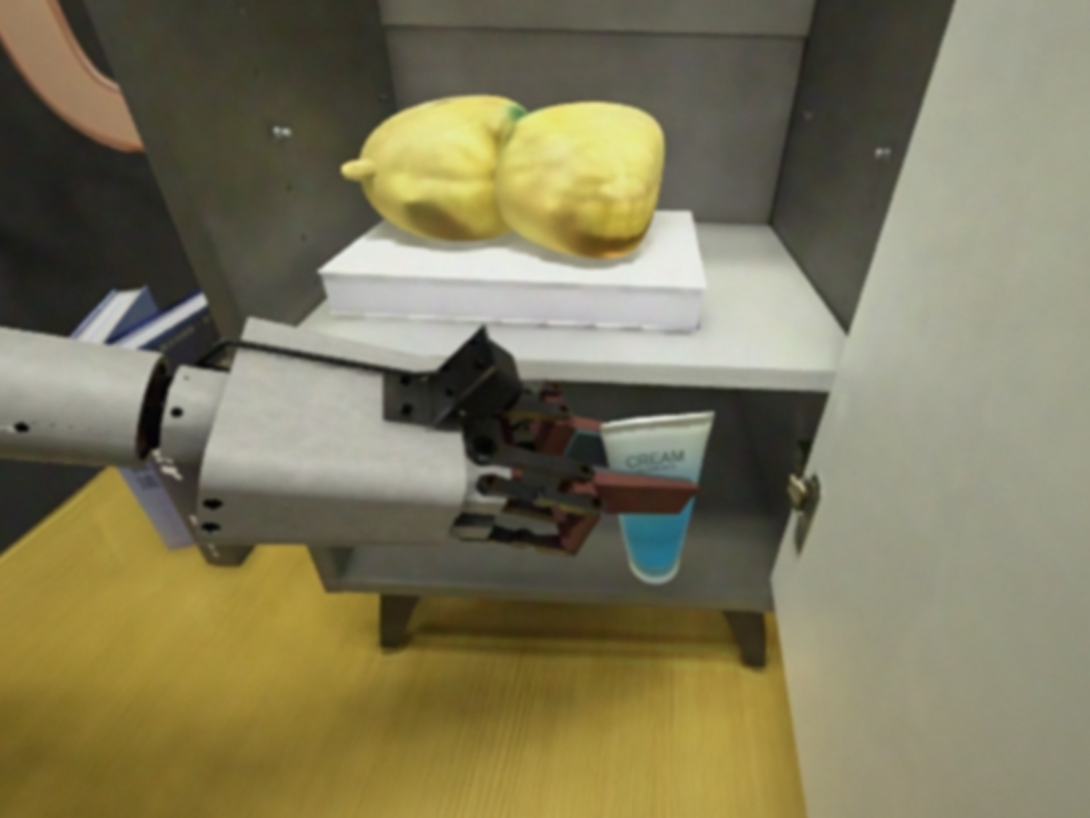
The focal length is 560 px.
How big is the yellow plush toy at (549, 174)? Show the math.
Real size: about 20.3 cm
Edge pixels: (361, 152), (659, 188)
Size in pixels = sqrt((659 - 361)^2 + (188 - 152)^2) = 300 px
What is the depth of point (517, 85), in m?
0.507
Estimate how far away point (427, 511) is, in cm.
20.0
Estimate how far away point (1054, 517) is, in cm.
15.0
